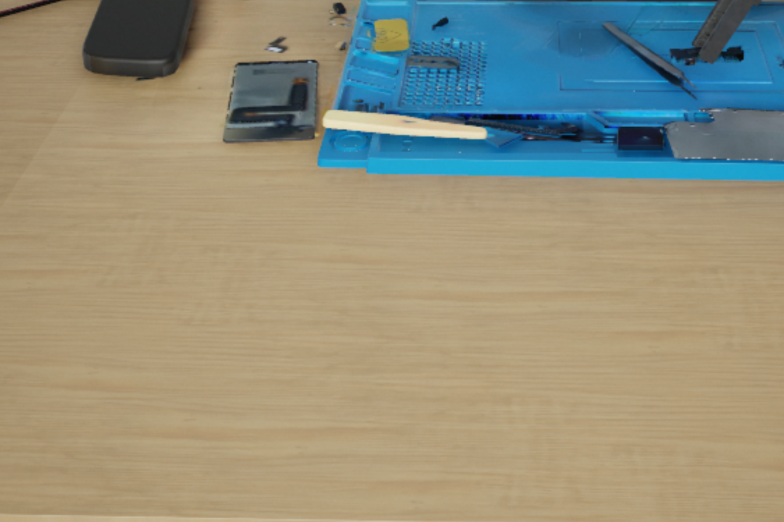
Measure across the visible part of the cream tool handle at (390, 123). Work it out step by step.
Physical size ≈ 12.1 cm
Endpoints: (323, 117), (487, 133)
Apparent size = √((487 − 323)² + (133 − 117)²) = 165 px
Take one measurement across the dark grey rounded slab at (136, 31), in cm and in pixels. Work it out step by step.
Physical size ≈ 8.1 cm
Endpoints: (89, 29), (187, 34)
Apparent size = √((187 − 89)² + (34 − 29)²) = 98 px
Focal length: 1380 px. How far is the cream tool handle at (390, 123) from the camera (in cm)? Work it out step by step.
Depth = focal length × physical size ÷ apparent size = 1380 × 12.1 ÷ 165 = 101.2 cm
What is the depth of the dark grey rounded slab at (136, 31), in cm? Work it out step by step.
Depth = focal length × physical size ÷ apparent size = 1380 × 8.1 ÷ 98 = 114.1 cm
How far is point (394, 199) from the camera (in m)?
0.951
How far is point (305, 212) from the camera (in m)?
0.938
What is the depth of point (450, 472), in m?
0.712
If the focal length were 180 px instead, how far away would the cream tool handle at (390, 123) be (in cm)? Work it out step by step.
Depth = focal length × physical size ÷ apparent size = 180 × 12.1 ÷ 165 = 13.2 cm
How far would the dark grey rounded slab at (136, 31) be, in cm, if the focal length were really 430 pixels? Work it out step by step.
Depth = focal length × physical size ÷ apparent size = 430 × 8.1 ÷ 98 = 35.5 cm
